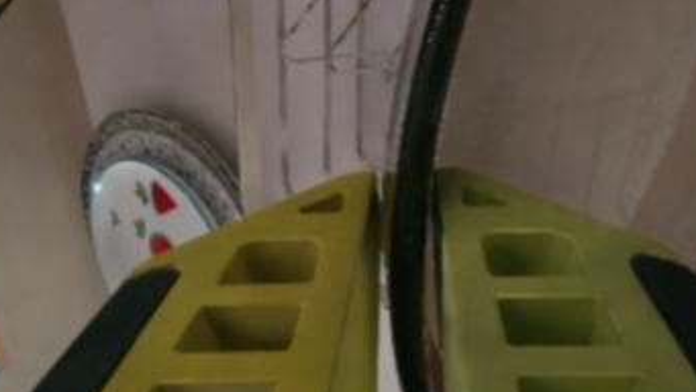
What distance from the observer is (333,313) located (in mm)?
64

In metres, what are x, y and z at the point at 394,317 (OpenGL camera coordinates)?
(0.007, -0.016, -0.087)

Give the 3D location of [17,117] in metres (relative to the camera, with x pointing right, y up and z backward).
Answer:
(-0.333, 0.086, -0.653)

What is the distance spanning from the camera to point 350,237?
7.7cm

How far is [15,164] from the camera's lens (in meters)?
0.657

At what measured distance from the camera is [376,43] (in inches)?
15.13

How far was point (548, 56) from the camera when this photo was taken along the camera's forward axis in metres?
0.122

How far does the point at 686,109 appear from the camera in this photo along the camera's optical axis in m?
0.176

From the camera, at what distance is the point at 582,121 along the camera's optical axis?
0.457 feet

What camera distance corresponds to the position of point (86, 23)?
0.591 m

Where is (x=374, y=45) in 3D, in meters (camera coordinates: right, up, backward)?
(0.019, 0.098, -0.386)

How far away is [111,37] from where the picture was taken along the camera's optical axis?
0.573m
